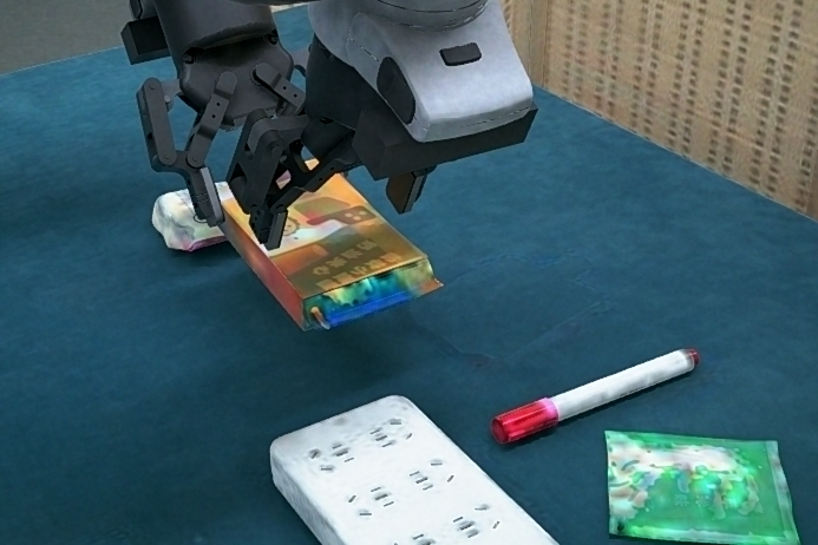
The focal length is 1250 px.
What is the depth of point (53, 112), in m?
1.180
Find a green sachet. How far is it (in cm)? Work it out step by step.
Location: (678, 479)
Endpoints: (608, 483), (790, 495)
Span in the image = sqrt((790 - 608)**2 + (495 - 483)**2) = 182 px
Physical span ~ 9.9 cm
Depth = focal length * physical span / span in the image = 1250 * 9.9 / 182 = 68.0 cm
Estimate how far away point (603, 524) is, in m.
0.674
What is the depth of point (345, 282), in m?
0.755
